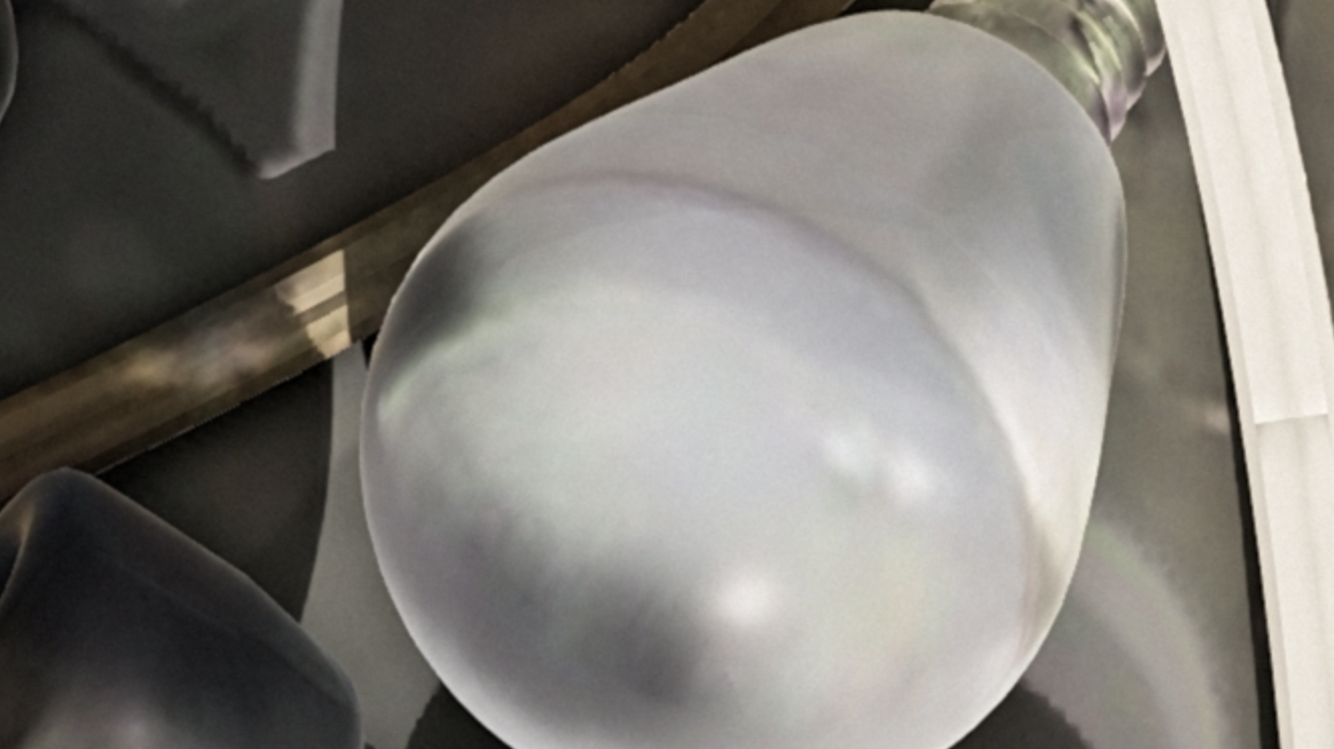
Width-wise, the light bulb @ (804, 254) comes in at 6.0 centimetres.
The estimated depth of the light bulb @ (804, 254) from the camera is 45.9 centimetres.
